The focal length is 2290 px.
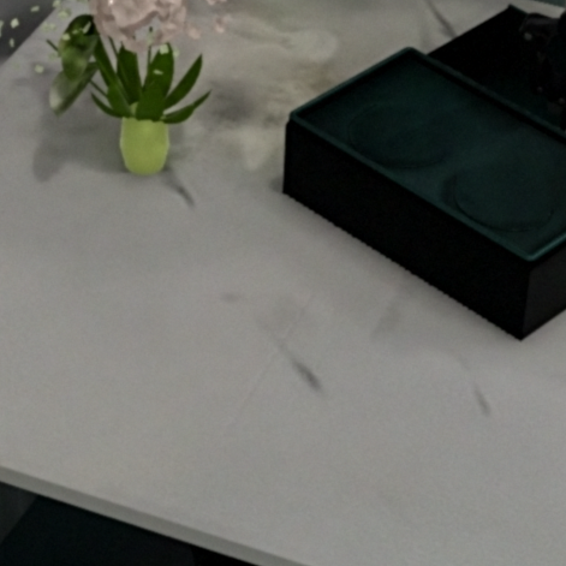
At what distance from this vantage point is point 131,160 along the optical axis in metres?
1.786

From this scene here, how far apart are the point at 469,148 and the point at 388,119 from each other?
69mm

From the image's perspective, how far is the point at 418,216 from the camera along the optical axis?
1675 mm

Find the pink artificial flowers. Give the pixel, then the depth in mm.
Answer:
(135,1), 1685 mm

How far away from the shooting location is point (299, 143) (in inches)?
68.43

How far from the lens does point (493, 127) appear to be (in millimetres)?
1741

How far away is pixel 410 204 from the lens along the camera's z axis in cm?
167.5

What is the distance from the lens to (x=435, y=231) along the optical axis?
1.668m

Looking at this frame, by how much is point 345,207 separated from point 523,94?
0.787 ft

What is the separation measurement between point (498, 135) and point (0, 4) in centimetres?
119.0

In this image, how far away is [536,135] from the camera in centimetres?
173.6

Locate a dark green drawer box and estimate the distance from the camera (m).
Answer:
(471, 204), 1.666 m

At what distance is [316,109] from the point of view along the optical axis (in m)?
1.751

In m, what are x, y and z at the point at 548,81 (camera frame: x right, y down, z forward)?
(0.205, -0.156, 1.765)

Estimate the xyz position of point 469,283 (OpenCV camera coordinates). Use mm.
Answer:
(136, 0, 1667)
